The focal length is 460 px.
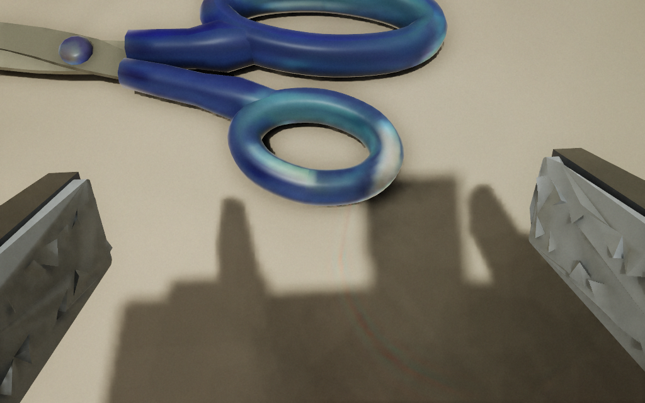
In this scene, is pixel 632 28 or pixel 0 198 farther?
pixel 632 28

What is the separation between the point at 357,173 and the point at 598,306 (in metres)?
0.081

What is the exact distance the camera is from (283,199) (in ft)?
0.469

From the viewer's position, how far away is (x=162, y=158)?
147mm

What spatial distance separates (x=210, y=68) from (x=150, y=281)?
0.070 metres

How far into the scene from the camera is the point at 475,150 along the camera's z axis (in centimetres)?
14.9

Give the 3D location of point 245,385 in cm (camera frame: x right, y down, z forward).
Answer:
(-2.1, 5.1, 12.6)

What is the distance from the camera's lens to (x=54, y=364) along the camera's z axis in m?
0.127

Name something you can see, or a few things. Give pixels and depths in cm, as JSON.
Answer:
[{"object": "blue handled scissors", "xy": [407, 45], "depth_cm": 14.5}]

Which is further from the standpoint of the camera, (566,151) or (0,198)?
(0,198)

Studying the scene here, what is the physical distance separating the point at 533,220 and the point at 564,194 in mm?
10

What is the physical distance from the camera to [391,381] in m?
0.127

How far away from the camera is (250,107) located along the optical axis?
0.448 feet

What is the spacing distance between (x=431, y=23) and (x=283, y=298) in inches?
3.86

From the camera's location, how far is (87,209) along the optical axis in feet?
0.215

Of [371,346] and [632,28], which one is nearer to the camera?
[371,346]

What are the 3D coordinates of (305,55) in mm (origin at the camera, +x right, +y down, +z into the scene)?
(-5, -46, 144)

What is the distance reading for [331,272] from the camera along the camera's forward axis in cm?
13.6
